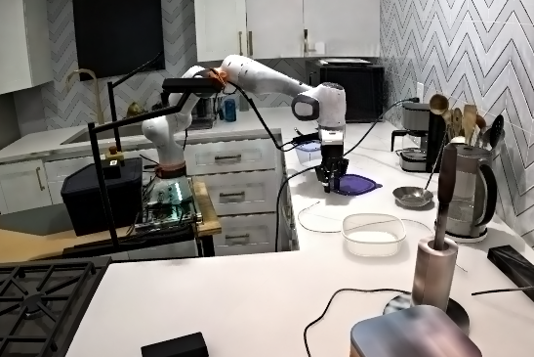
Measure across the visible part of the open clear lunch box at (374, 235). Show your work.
Real span ≈ 16.3 cm
Endpoints: (341, 235), (406, 235)
Span in pixels = 406 - 341 = 65 px
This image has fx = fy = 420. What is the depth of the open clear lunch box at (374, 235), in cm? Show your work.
Distance from the camera = focal length × real span / span in pixels = 420 × 16.3 / 65 = 105.3 cm
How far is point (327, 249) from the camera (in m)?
1.069
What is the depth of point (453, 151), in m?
0.640
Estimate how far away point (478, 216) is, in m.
1.043
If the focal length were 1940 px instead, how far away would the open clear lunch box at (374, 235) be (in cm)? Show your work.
Distance from the camera = focal length × real span / span in pixels = 1940 × 16.3 / 65 = 486.5 cm
